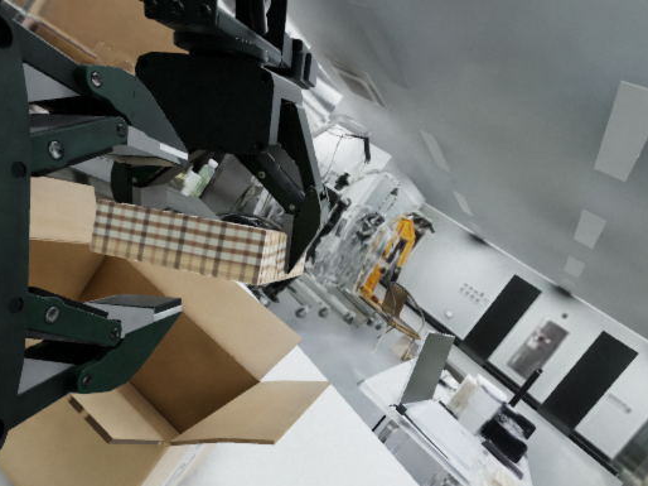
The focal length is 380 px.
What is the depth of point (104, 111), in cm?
11.4
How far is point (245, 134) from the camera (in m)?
0.20
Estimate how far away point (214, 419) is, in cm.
25.7
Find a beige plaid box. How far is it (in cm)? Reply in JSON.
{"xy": [112, 234], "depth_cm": 20.6}
